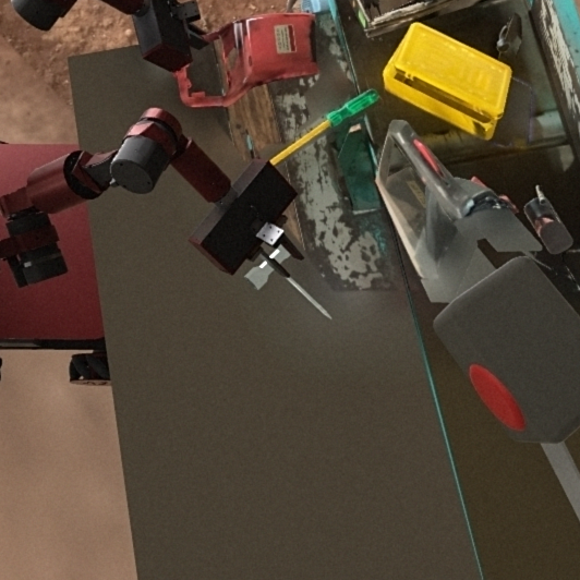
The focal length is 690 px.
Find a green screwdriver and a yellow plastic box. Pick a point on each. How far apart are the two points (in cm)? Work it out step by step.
Green screwdriver: pixel (364, 97), depth ≈ 117.7 cm
Yellow plastic box: pixel (476, 81), depth ≈ 114.3 cm
Difference across the image ≈ 18.4 cm
Depth difference = 117.7 − 114.3 = 3.4 cm
Total distance = √(difference across the image² + depth difference²) = √(18.4² + 3.4²) = 18.7 cm
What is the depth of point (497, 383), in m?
0.96
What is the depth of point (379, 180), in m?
1.14
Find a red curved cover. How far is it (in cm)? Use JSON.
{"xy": [277, 37], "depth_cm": 108.6}
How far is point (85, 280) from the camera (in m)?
1.79
